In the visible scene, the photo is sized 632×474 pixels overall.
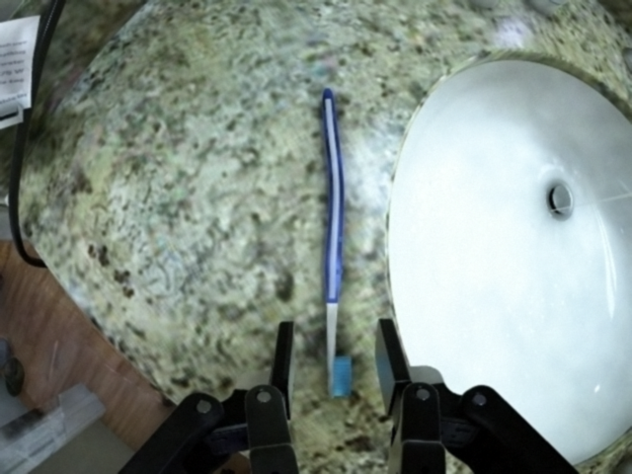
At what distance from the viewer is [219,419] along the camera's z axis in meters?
0.09

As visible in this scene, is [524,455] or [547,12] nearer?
[524,455]

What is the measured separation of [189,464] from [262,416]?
0.04m

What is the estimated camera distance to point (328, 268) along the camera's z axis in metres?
0.17

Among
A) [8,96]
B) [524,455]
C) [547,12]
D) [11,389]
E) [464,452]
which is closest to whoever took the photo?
[524,455]

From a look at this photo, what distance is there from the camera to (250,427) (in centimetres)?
8.1

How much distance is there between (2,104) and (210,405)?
0.19 metres

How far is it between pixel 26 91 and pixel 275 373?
0.607ft

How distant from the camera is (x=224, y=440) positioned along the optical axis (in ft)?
0.28

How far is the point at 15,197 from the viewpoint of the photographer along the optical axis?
0.15 m

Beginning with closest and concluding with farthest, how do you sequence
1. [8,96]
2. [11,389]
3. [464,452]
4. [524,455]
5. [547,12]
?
[524,455]
[464,452]
[8,96]
[547,12]
[11,389]

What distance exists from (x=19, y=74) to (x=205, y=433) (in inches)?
7.50

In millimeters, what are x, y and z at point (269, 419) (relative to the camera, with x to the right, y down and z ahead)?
(-14, 53, 84)

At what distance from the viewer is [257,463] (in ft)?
0.22

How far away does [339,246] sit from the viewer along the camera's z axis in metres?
0.17

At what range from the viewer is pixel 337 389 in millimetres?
173

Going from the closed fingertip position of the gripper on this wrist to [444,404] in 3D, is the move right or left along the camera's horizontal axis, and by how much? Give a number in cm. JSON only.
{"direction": "right", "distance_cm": 3.4}

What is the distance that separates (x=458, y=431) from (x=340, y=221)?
11.9 cm

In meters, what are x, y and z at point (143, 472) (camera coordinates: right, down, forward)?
(-0.046, 0.063, 0.062)

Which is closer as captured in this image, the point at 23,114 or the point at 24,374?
the point at 23,114

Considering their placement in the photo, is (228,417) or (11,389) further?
(11,389)

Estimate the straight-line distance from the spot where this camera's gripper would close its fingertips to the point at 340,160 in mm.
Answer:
94

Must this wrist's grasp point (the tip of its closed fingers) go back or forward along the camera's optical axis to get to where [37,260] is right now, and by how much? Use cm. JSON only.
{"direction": "forward", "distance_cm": 7.3}

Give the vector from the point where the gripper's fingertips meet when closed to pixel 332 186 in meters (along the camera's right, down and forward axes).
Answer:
(0.000, -0.071, 0.037)

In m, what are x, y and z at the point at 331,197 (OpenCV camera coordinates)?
(0.008, -0.022, 0.177)

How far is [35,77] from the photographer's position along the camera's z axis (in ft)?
0.36

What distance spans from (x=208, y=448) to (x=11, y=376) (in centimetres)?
171.7
